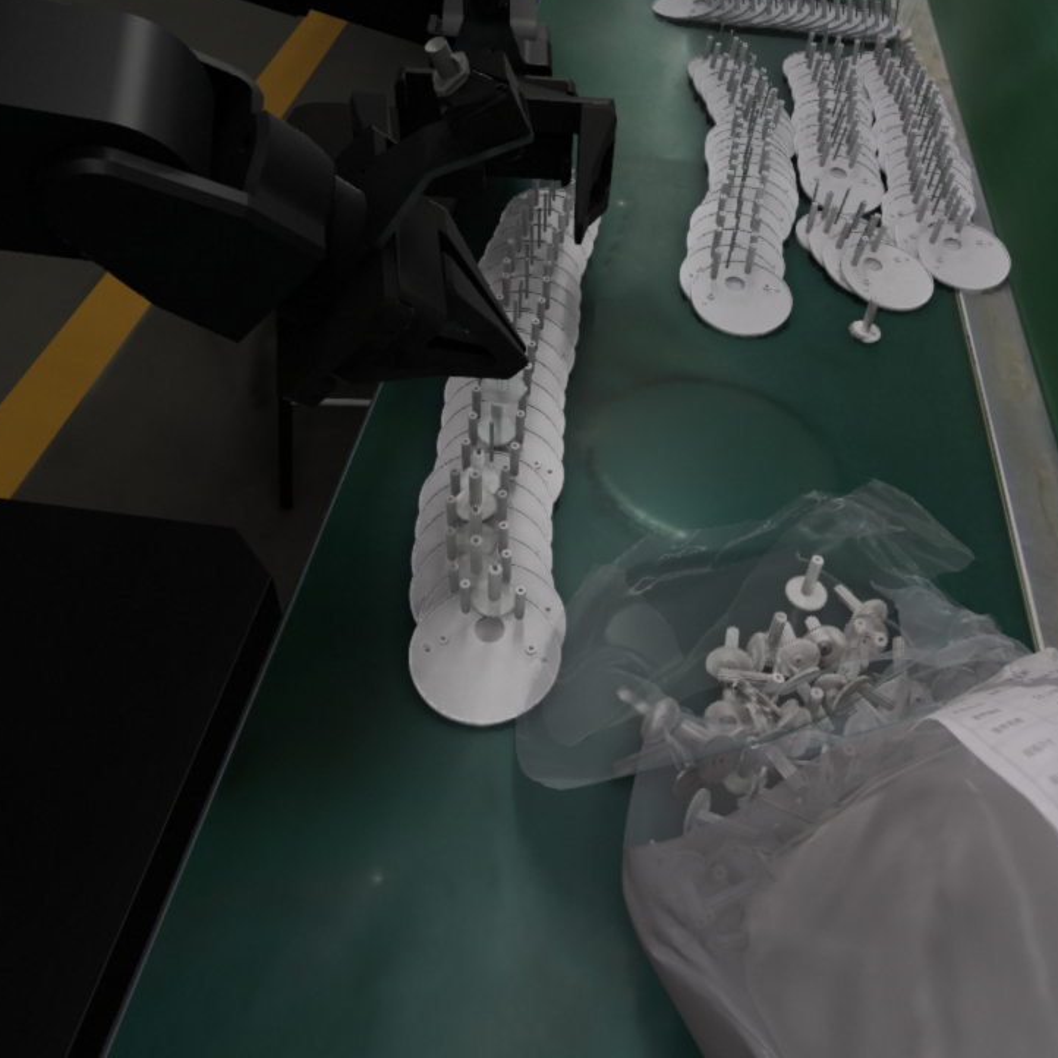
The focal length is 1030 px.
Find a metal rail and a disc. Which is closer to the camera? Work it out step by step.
Metal rail: pixel (1044, 561), depth ≈ 53.8 cm
Disc: pixel (976, 261), depth ≈ 72.0 cm
Comparison: 53.8 < 72.0
Closer to the camera: metal rail
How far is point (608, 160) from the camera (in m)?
0.604
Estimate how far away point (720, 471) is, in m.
0.560
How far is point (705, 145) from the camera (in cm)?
78.9
